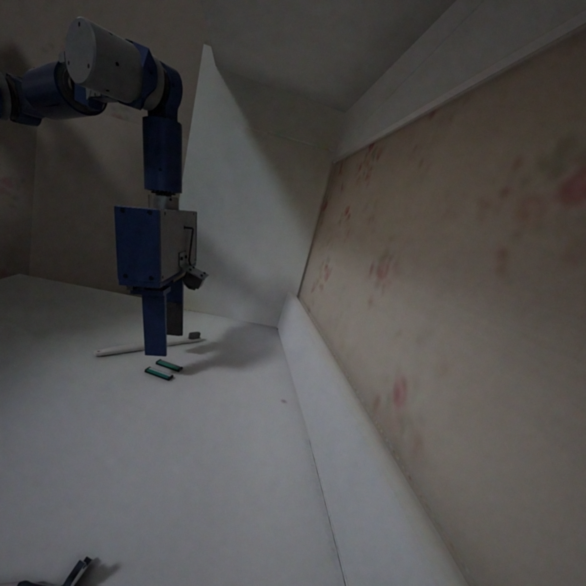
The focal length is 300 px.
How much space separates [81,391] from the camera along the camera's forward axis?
34.8cm

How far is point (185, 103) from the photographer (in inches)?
26.69

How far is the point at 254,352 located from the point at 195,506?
1.022ft

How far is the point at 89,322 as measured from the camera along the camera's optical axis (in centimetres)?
50.7

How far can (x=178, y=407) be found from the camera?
1.189 feet

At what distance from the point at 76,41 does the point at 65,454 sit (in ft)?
1.22

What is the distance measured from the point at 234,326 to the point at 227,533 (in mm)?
439

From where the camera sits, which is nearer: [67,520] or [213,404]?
[67,520]

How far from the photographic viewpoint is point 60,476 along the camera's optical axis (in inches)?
9.74

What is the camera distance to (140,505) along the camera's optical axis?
241 millimetres

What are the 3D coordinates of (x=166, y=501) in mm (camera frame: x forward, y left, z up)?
(250, 105, -173)

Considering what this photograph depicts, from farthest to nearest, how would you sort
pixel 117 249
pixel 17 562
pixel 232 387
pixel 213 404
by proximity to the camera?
pixel 232 387 → pixel 213 404 → pixel 117 249 → pixel 17 562

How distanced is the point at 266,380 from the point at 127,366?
7.79 inches

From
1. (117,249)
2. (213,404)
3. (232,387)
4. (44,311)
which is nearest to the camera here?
(117,249)

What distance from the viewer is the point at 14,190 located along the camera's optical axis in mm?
675

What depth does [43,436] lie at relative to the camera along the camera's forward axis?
0.917 ft

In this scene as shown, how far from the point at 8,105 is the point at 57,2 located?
0.37 metres

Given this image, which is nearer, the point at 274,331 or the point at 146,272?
the point at 146,272

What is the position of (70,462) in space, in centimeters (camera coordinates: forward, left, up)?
(26.1, 19.3, -14.7)

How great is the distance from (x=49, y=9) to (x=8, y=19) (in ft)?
0.27

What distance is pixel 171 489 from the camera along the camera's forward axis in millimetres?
261

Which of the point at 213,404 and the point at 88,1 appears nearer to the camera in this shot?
the point at 213,404

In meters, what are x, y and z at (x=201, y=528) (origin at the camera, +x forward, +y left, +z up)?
(0.236, 0.072, -0.184)
